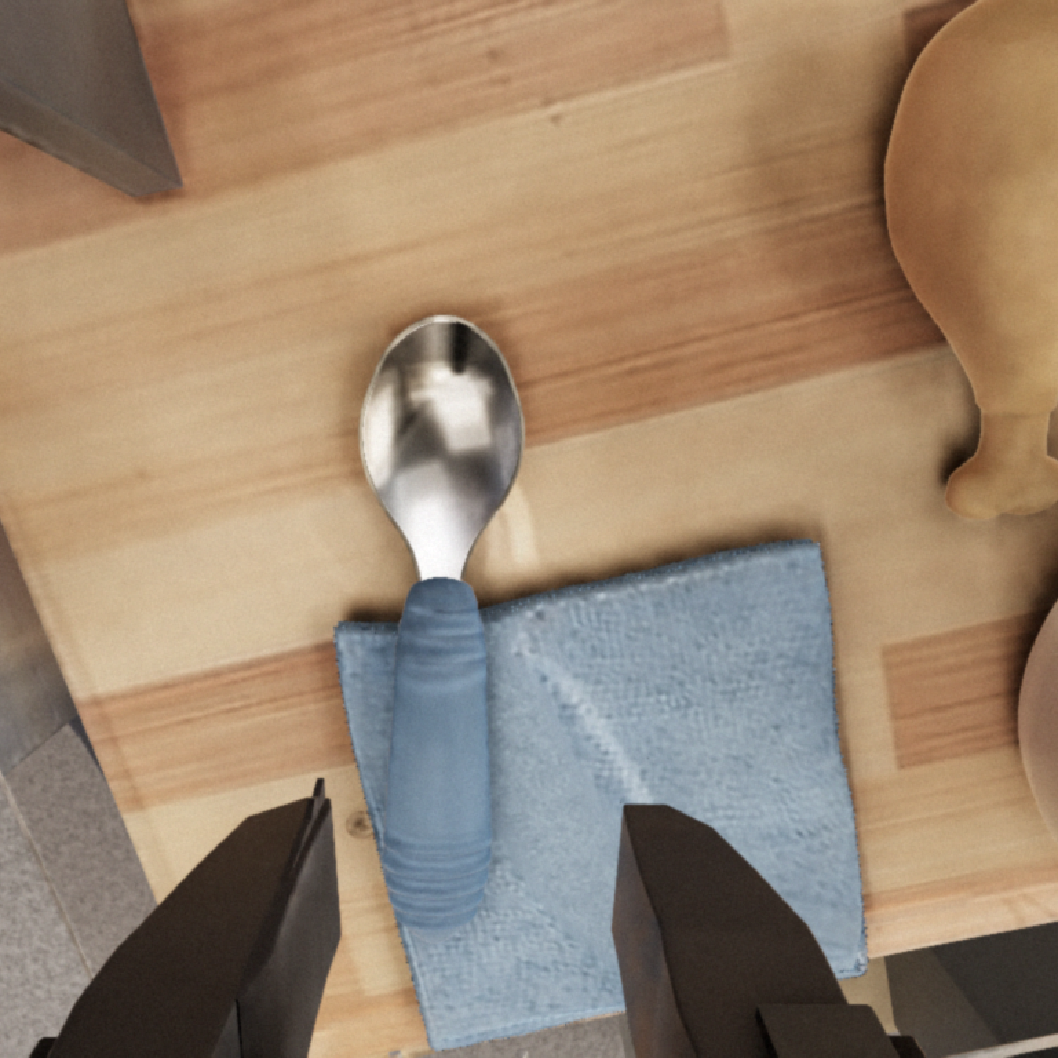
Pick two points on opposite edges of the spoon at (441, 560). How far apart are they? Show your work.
Actual size ≈ 12.8 cm
Edge pixels: (441, 315), (441, 941)
Size in the image = 941 - 315 = 626 px
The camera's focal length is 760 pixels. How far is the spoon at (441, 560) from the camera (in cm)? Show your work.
Distance = focal length · actual size / size in the image = 760 · 12.8 / 626 = 15.5 cm
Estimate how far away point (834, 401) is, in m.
0.152
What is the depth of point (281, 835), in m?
0.094
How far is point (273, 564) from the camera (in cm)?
16.1
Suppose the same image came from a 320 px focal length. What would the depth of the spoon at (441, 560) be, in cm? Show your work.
Distance = focal length · actual size / size in the image = 320 · 12.8 / 626 = 6.5 cm
